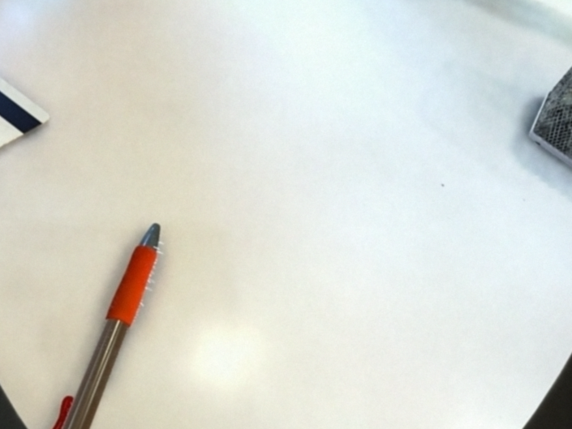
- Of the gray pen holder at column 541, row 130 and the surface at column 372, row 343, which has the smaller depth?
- the surface at column 372, row 343
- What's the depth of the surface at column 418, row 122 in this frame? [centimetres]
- approximately 34.6 centimetres
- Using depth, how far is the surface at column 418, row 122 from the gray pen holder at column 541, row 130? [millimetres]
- approximately 117 millimetres
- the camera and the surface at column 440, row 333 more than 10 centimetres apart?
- yes
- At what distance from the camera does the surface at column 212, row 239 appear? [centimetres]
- approximately 24.1 centimetres
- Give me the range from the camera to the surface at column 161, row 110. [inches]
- approximately 10.9 inches
